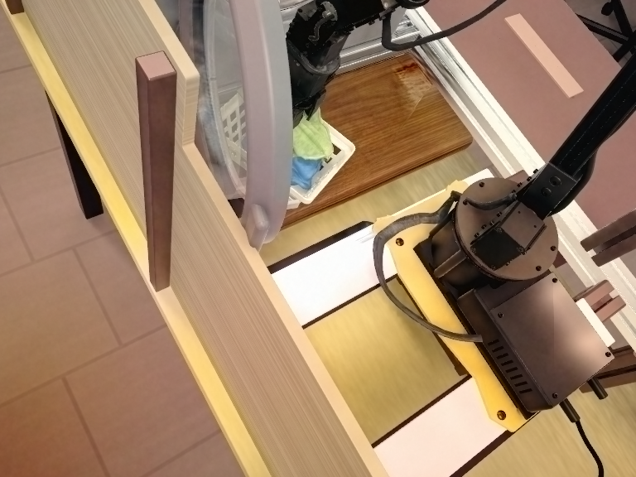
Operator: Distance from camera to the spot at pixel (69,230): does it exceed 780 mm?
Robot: yes
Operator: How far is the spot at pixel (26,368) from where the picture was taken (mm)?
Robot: 1265
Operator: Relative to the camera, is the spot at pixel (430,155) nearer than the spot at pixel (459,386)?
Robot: no
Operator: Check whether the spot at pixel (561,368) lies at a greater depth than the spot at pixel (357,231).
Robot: no
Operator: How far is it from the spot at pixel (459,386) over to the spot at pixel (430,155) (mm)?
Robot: 341
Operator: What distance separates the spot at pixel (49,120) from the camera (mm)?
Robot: 1543
